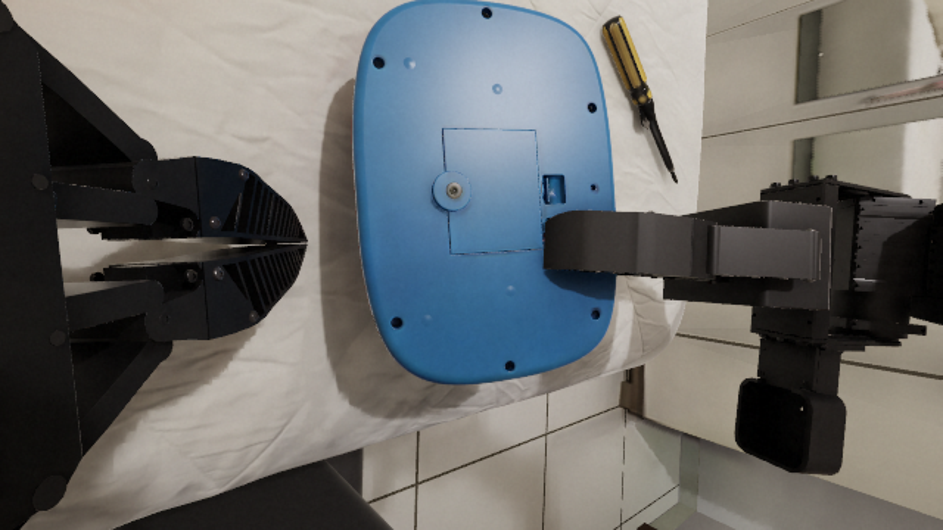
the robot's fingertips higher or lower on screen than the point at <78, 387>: higher
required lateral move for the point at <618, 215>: right
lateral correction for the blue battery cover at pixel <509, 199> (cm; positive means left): -9.6
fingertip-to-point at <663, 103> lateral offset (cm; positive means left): -24.8
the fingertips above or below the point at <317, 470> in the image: above
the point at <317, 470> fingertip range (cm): 29.7
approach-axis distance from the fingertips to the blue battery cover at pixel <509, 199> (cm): 3.0
